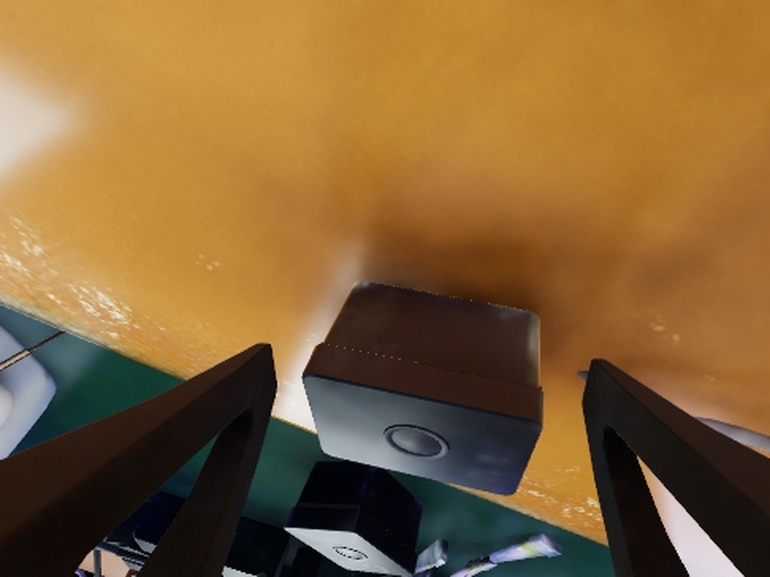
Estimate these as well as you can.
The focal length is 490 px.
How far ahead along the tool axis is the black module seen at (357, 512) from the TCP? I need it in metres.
about 0.038 m
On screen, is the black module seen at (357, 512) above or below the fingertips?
below
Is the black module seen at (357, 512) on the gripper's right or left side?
left
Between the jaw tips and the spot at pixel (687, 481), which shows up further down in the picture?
the spot at pixel (687, 481)
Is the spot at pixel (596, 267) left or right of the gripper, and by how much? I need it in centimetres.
right: 3.7 cm
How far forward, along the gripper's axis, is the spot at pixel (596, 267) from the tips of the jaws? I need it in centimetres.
about 0.7 cm
